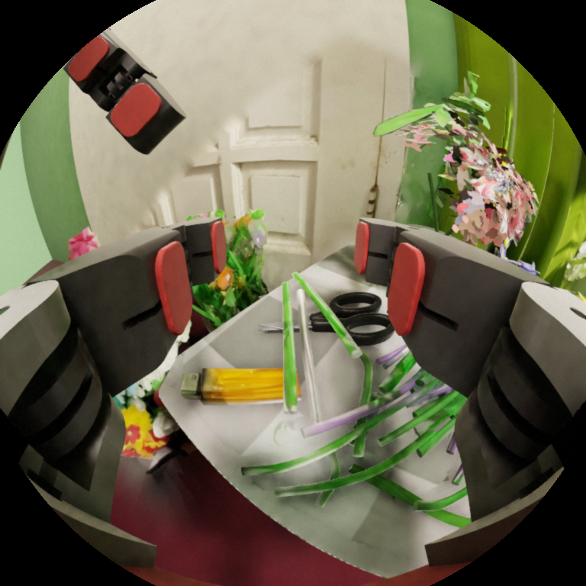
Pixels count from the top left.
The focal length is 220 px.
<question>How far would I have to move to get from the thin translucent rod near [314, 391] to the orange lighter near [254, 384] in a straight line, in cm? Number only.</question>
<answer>3.9</answer>
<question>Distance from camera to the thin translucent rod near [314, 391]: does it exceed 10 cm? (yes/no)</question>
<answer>yes</answer>
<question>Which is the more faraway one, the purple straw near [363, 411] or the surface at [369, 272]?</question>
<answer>surface at [369, 272]</answer>
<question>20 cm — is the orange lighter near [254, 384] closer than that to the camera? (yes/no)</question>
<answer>yes</answer>
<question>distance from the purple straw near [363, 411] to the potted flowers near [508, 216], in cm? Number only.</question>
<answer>15.6</answer>
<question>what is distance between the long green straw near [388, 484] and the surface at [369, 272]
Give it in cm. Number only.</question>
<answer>13.0</answer>
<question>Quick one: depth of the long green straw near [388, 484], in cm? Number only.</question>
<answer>8.4</answer>
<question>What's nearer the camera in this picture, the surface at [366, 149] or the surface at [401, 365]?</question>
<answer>surface at [401, 365]</answer>
